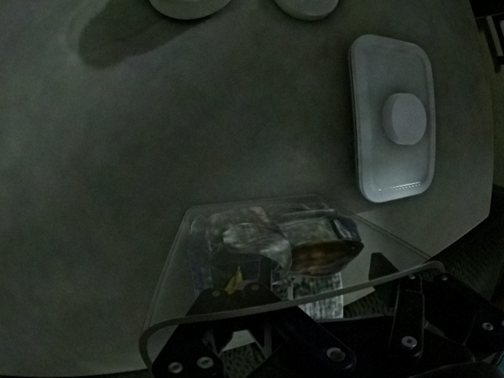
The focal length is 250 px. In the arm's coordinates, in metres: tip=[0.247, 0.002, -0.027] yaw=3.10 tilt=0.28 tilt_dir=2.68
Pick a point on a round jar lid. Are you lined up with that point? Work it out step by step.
Round jar lid: at (316, 0)
Where the gripper would land: (314, 254)
Gap right in the image: about 0.031 m
Gap up in the image: about 0.212 m
Image right, in the arm's axes = (cos(yaw), sin(yaw)) = (cos(3.10), sin(3.10)) = (-0.999, 0.042)
Image up, in the arm's axes = (-sin(yaw), cos(yaw)) = (-0.042, -0.999)
Move = gap right * image right + gap up * image up = 0.031 * (-0.999, 0.042) + 0.212 * (-0.042, -0.999) = (-0.040, -0.210) m
Goal = tip + move = (0.247, 0.002) + (-0.040, -0.210) = (0.207, -0.208) m
Length of the move = sqrt((-0.040)^2 + (-0.210)^2) = 0.214 m
Lined up (within 0.02 m)? 0.214 >= 0.02, so no
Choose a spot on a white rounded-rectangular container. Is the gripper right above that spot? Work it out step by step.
White rounded-rectangular container: at (405, 117)
Where the gripper would land: (314, 254)
Gap right in the image: about 0.105 m
Gap up in the image: about 0.101 m
Image right, in the arm's axes = (cos(yaw), sin(yaw)) = (cos(3.10), sin(3.10)) = (-0.999, 0.042)
Image up, in the arm's axes = (-sin(yaw), cos(yaw)) = (-0.042, -0.999)
Move = gap right * image right + gap up * image up = 0.105 * (-0.999, 0.042) + 0.101 * (-0.042, -0.999) = (-0.109, -0.096) m
Goal = tip + move = (0.247, 0.002) + (-0.109, -0.096) = (0.138, -0.094) m
Length of the move = sqrt((-0.109)^2 + (-0.096)^2) = 0.145 m
Lined up (within 0.02 m)? 0.145 >= 0.02, so no
